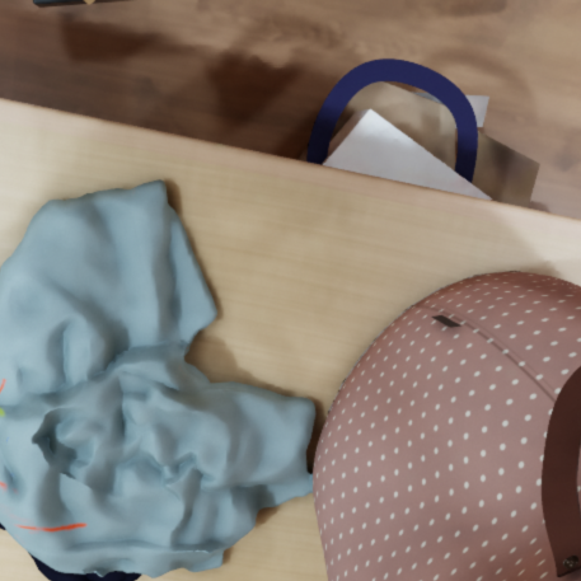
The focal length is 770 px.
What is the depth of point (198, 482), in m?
0.69
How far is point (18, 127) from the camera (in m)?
0.66
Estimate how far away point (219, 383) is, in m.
0.71
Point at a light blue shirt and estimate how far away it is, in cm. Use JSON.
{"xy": [90, 404], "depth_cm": 62.6}
